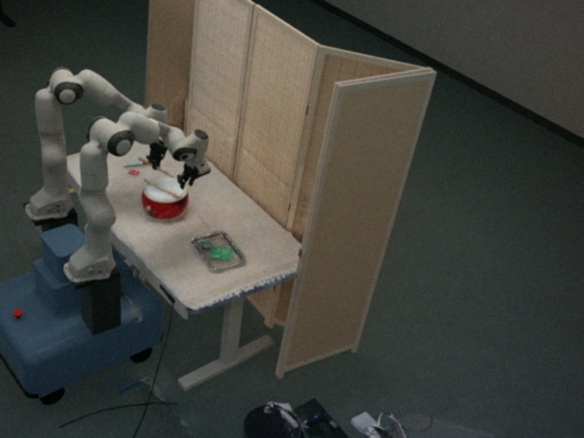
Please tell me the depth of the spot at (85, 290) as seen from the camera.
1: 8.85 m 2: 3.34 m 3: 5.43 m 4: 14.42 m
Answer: 2
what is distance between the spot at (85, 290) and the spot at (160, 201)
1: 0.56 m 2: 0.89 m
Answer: 1
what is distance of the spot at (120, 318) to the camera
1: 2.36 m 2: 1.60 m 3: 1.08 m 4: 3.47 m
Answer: 4
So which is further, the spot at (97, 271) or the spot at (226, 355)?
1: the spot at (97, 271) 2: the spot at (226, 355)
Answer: 2
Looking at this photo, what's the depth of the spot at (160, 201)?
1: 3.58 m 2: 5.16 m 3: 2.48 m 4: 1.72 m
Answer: 1
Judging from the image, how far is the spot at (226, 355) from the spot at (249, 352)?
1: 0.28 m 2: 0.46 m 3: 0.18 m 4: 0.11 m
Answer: 3
